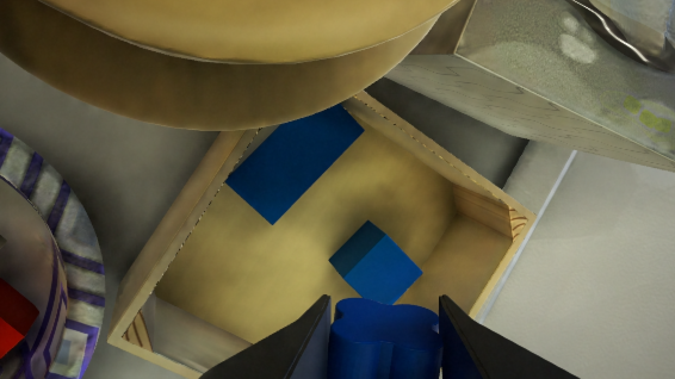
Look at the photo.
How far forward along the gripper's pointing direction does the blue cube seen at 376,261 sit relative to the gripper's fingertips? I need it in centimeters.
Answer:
The blue cube seen at 376,261 is 8.3 centimeters ahead.
